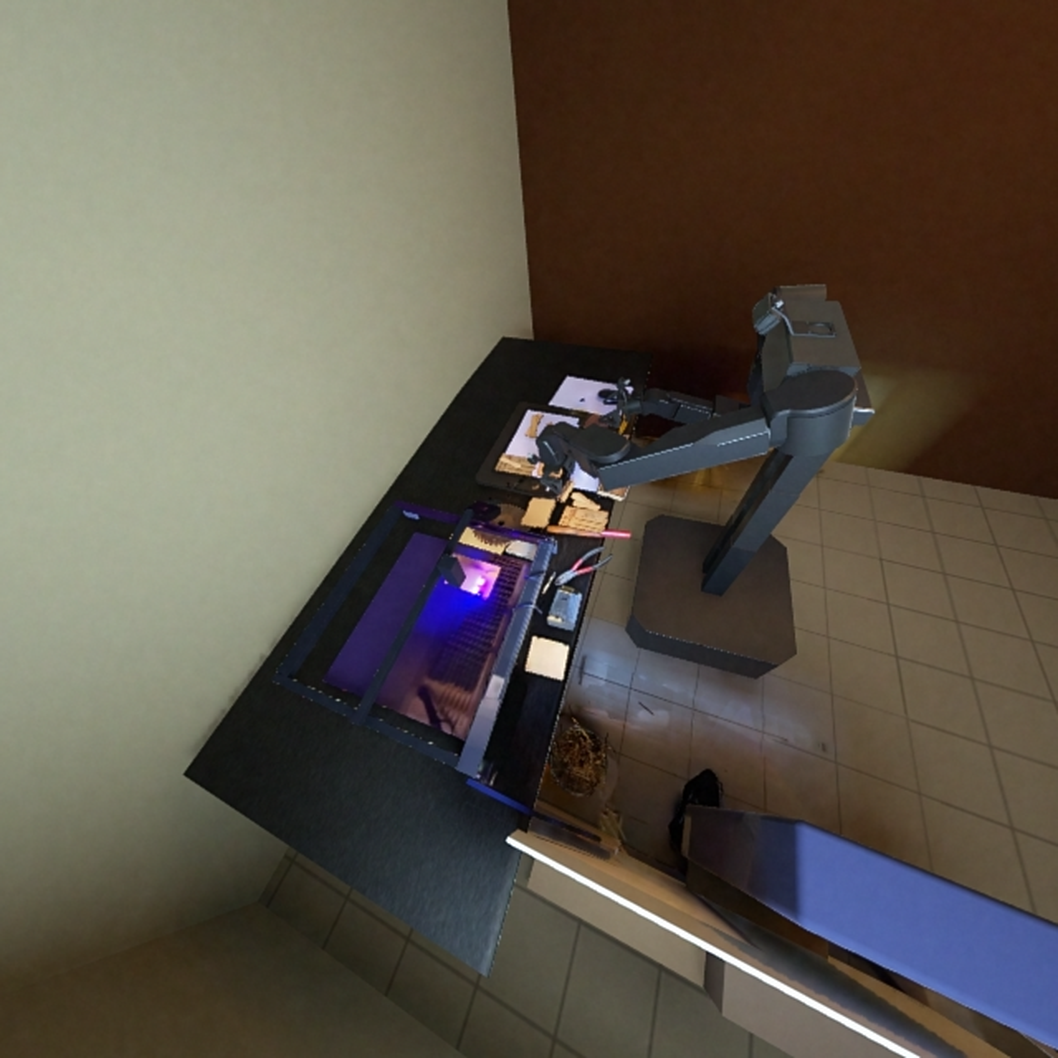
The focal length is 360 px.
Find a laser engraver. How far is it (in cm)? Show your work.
Position in the image: (521, 617)
Endpoints: (374, 728), (476, 501)
Apparent span = sqrt((476 - 374)^2 + (728 - 501)^2) = 249 px
Real span: about 63.2 cm
Distance from the camera = focal length * real span / apparent span = 360 * 63.2 / 249 = 91.4 cm
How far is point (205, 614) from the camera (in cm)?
86.2
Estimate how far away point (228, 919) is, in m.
1.122
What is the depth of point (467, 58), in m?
1.184
